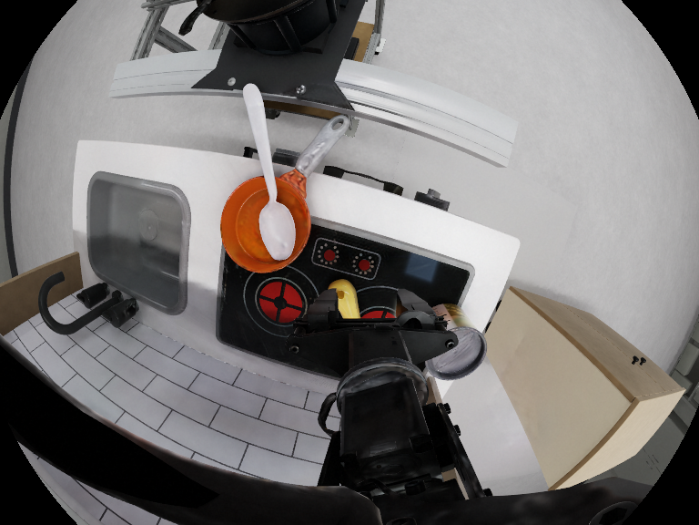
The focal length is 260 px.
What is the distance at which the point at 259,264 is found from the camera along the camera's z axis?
0.800ft

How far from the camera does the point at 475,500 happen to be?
0.03 meters

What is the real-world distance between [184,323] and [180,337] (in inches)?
1.25

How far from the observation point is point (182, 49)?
0.827 ft

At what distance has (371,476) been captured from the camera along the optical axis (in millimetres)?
64

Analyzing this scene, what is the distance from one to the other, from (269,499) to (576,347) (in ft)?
2.45

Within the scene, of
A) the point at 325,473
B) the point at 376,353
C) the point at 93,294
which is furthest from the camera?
the point at 93,294

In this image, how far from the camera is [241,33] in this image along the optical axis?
13.5cm

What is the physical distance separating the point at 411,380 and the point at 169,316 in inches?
14.03

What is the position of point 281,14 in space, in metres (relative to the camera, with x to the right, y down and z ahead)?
(-0.043, -0.158, 0.108)

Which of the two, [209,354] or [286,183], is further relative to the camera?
[209,354]

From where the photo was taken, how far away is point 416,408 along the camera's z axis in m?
0.07

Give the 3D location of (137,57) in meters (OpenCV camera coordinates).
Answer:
(-0.282, -0.272, 0.184)

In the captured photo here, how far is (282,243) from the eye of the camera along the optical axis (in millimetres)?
249

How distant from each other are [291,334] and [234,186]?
7.40 inches

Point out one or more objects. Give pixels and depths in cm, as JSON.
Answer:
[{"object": "white spoon", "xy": [282, 234], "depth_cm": 24.6}, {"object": "orange pan", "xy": [241, 201], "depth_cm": 24.2}, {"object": "tap spout", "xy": [95, 313], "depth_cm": 24.6}, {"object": "tap knob", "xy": [95, 291], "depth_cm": 27.0}]

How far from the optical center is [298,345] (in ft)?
0.46

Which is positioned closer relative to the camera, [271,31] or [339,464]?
[339,464]
